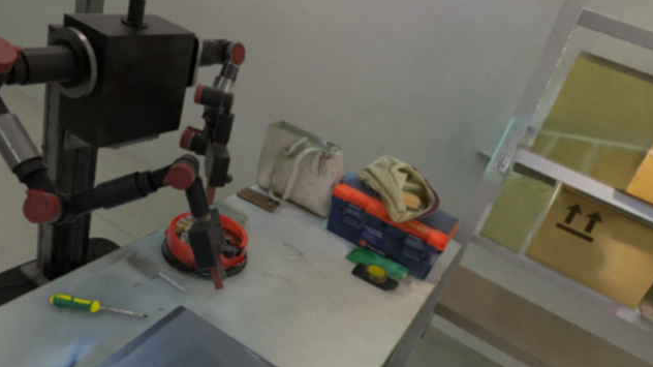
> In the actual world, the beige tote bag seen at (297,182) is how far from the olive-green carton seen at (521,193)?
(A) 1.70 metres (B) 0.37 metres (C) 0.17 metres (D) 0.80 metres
D
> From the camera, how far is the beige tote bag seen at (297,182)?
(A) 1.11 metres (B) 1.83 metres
B
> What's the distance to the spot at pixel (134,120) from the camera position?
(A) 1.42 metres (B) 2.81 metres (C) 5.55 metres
A
